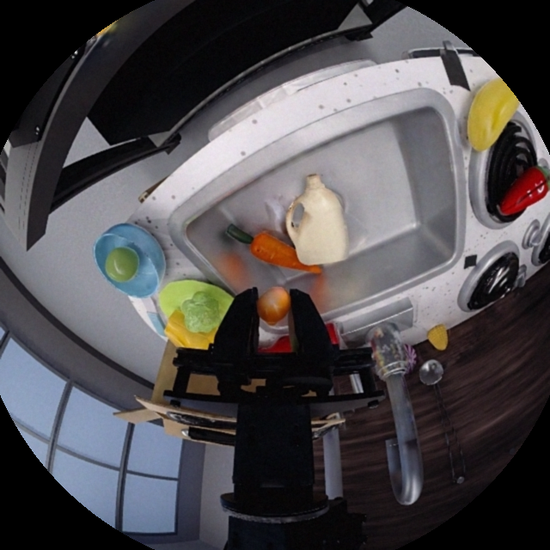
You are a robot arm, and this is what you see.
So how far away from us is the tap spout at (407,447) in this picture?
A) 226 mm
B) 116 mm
B

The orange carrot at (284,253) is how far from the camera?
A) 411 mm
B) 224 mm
B

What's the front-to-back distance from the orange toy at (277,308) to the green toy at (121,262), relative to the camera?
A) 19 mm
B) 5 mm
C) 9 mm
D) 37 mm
D

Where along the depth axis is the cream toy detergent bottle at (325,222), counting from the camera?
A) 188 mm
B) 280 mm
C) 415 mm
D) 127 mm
A

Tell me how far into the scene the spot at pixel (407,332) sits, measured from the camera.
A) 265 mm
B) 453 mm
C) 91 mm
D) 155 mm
A

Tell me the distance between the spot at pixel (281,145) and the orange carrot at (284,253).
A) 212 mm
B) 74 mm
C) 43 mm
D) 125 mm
D

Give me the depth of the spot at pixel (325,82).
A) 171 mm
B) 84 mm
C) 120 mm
B

